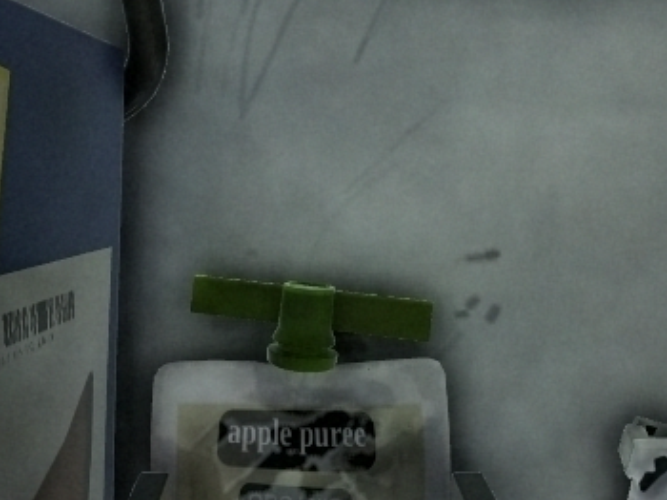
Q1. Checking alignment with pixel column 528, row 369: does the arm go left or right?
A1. Right for pixel column 528, row 369.

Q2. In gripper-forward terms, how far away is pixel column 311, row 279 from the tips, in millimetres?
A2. Around 22 millimetres forward.

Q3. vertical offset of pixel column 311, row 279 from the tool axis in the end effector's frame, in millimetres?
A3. It's 51 millimetres up in the gripper's frame.

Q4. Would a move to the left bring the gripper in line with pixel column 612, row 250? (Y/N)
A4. N

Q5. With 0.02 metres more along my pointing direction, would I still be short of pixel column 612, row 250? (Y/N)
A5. N

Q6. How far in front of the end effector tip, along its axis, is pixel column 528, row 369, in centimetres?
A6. That'd be 1 centimetre.

